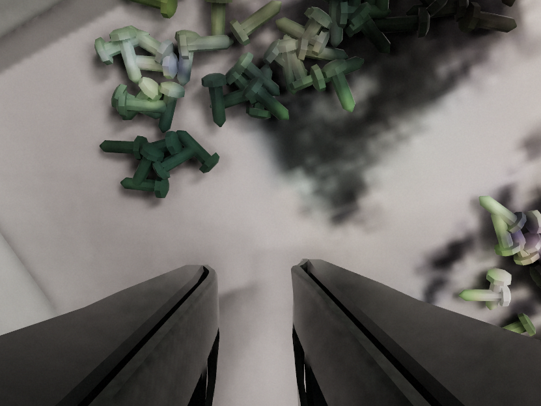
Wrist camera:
Measured from the camera, the screws @ (260,81) are 3 inches away.
Of the spot at (349,4) and the spot at (279,267), the more remote from the camera is the spot at (279,267).
Judging by eye, the spot at (521,57) is 3 inches from the camera.
The camera sees the spot at (131,134) at a depth of 4 inches.
The depth of the spot at (357,87) is 3 inches.
Of the spot at (14,332) and the spot at (313,15), the more distant from the viewpoint is the spot at (313,15).
